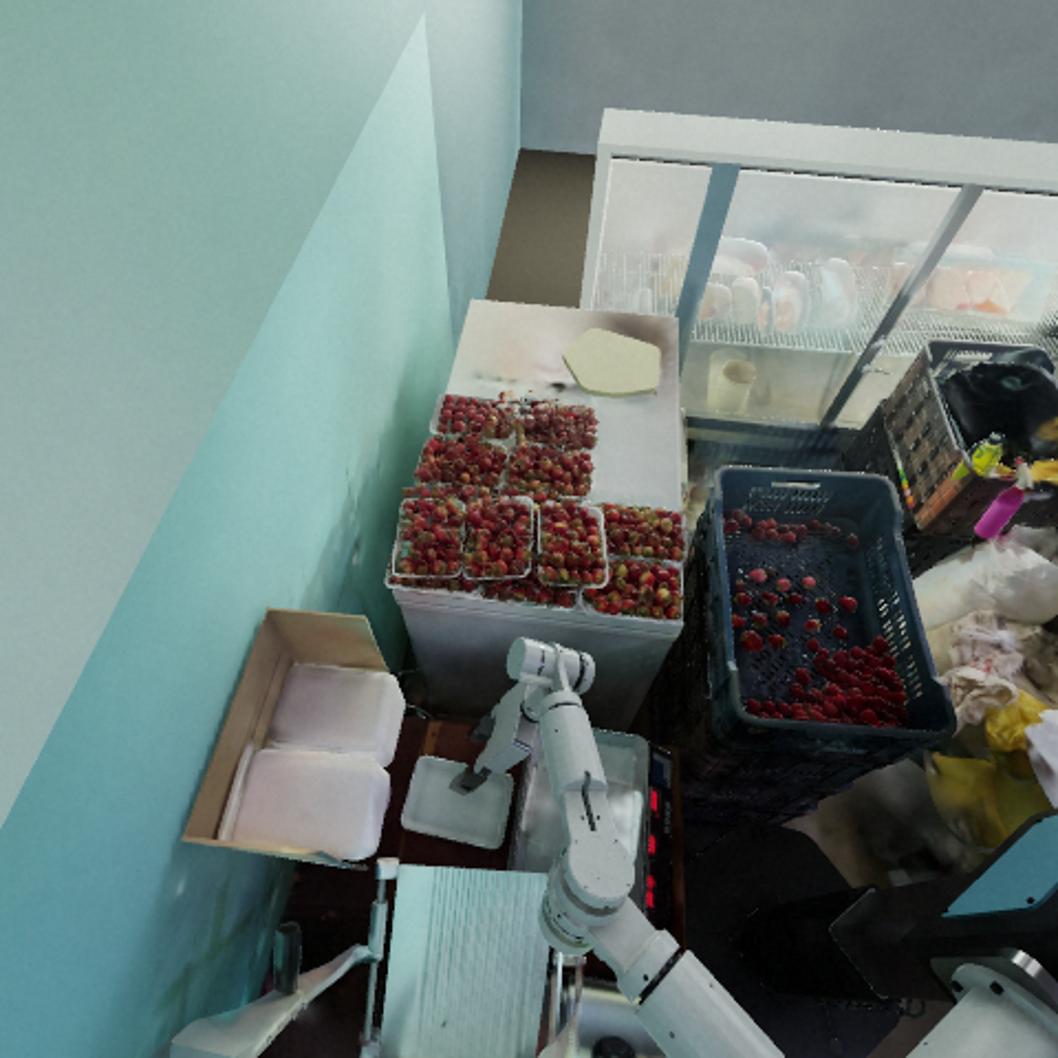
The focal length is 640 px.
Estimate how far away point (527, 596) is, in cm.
137.4
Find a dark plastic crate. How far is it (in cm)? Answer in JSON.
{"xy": [931, 521], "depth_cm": 202.2}
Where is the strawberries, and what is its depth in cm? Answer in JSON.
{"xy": [543, 583], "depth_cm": 137.2}
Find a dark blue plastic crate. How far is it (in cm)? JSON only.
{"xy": [854, 499], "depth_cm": 151.9}
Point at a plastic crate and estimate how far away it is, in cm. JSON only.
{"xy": [843, 772], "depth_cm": 141.5}
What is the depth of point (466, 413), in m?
1.643
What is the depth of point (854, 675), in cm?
134.1
